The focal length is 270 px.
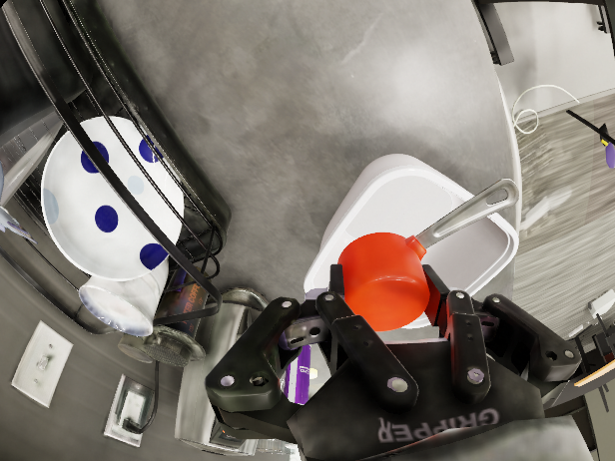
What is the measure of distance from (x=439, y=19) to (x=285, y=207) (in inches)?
9.86

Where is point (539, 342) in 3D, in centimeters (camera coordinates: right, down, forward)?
(8.9, 4.1, 7.2)

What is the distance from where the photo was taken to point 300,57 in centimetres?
20.5

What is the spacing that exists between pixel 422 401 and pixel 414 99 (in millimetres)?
241

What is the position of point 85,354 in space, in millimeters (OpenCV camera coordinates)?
(-350, 184, 297)

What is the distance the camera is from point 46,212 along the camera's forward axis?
125mm

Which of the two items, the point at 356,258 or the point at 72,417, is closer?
the point at 356,258

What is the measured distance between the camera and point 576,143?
92.1 centimetres

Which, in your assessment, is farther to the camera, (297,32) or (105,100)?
(105,100)

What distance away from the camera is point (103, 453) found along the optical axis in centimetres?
23.1

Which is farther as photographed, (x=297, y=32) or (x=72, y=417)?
(x=72, y=417)

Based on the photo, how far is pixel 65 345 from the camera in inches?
10.68

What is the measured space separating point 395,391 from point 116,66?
0.292m

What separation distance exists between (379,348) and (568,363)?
7.5 cm

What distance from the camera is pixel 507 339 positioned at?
0.326ft

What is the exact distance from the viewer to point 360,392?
0.069m

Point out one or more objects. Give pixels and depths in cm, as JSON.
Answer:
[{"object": "black dish rack", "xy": [109, 175], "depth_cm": 14.7}]

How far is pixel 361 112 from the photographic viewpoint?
234 mm
